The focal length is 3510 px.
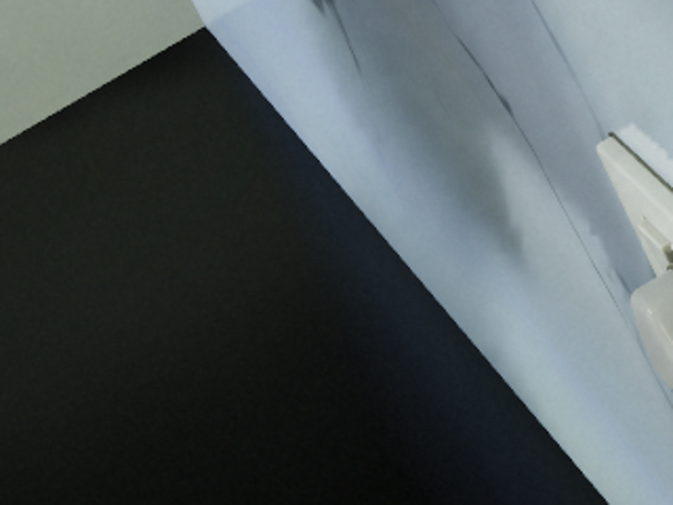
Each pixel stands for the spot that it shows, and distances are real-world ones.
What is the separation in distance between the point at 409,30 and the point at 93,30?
3.077 ft

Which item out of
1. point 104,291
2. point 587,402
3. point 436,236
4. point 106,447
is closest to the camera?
point 587,402

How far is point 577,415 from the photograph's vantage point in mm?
1728

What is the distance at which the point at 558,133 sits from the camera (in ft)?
4.318

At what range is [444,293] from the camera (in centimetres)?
198.3

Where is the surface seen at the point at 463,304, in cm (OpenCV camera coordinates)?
(7.0, 2.8, 192.3)

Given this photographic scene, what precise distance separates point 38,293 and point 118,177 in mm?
122

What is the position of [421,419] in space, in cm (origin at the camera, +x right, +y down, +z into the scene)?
(4.7, 9.3, 194.5)

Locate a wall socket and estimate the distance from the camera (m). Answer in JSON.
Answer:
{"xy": [663, 236], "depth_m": 1.182}

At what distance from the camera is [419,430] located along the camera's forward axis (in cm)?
193.7

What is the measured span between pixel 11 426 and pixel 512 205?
671 millimetres

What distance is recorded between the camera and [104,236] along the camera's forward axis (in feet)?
7.490

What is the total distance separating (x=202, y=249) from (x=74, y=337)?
98mm

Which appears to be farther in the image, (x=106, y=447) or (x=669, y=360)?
(x=106, y=447)

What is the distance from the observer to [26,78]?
2.449 meters

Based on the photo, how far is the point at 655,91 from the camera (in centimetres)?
109.9

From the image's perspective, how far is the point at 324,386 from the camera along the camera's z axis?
6.617 feet

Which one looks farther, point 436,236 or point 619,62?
point 436,236
